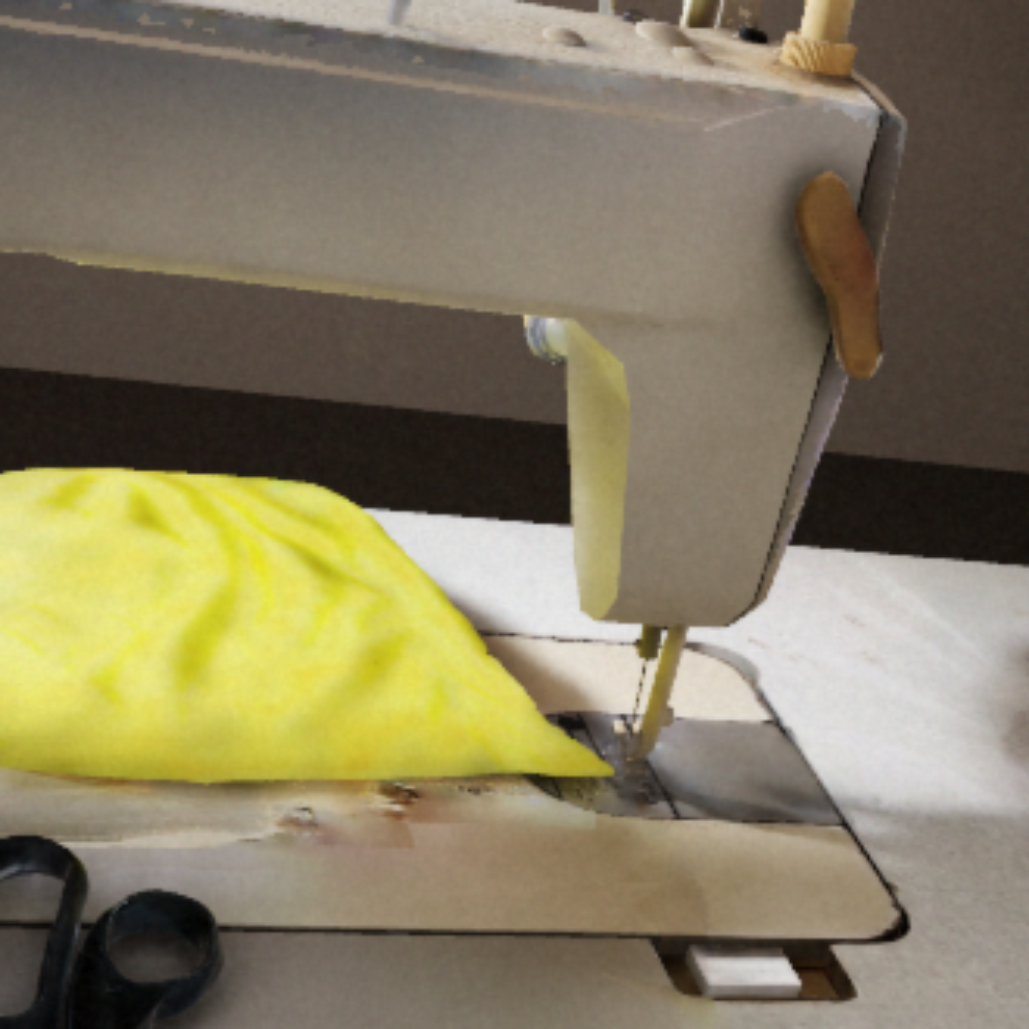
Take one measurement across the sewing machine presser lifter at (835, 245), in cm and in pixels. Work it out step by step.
Physical size: about 5.4 cm
Edges: (813, 177), (876, 370)
Size in pixels = sqrt((876 - 813)^2 + (370 - 177)^2) = 203 px
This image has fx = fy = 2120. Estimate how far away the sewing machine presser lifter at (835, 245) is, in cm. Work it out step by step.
Distance = focal length * physical size / size in pixels = 2120 * 5.4 / 203 = 56.4 cm
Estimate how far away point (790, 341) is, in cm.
57.8
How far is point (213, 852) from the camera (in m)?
0.585
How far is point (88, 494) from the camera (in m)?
0.771
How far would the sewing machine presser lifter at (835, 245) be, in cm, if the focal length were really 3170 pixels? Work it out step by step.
Distance = focal length * physical size / size in pixels = 3170 * 5.4 / 203 = 84.3 cm
